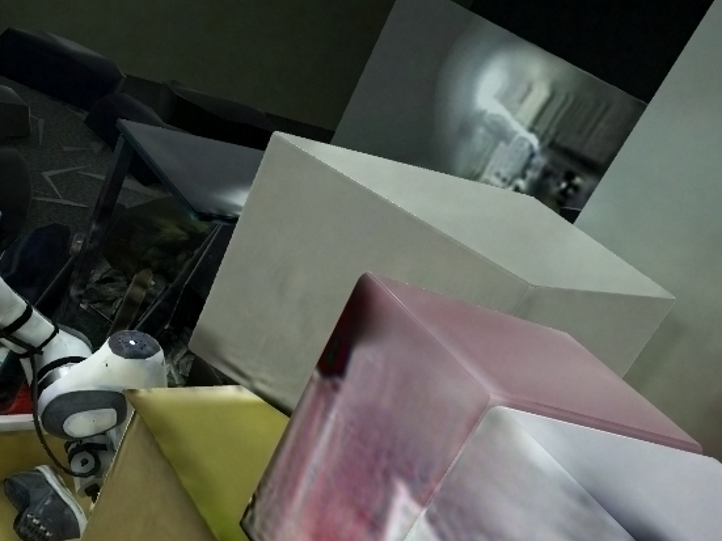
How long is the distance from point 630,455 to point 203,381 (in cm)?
135.2

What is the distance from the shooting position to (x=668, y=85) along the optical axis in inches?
46.05

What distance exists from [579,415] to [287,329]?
1.376 ft

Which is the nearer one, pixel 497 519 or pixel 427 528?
pixel 497 519

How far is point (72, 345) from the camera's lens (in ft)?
3.598

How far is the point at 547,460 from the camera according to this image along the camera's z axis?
1.606 ft

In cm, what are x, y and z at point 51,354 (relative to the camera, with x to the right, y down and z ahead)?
(-43.0, 11.7, 107.3)

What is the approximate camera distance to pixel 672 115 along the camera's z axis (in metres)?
1.162

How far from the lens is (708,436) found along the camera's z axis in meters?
1.090

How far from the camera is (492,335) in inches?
24.38

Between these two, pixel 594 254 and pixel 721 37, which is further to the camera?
pixel 721 37

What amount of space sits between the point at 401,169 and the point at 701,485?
54.1 centimetres

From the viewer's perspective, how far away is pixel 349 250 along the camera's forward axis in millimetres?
853

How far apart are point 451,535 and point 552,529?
8.3cm

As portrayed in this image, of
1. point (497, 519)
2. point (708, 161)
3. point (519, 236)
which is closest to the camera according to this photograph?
point (497, 519)

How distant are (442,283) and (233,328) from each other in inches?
10.56

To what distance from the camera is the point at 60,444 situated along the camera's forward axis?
4.322 feet

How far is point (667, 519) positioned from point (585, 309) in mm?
419

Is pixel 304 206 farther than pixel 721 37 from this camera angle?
No

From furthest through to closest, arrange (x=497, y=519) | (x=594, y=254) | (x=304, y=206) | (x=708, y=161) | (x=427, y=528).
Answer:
(x=708, y=161)
(x=594, y=254)
(x=304, y=206)
(x=427, y=528)
(x=497, y=519)

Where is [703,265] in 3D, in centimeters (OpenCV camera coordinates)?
(48.3, -0.7, 111.4)

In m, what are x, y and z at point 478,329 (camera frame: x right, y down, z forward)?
(0.093, 0.047, 0.619)

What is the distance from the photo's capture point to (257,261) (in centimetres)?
89.9
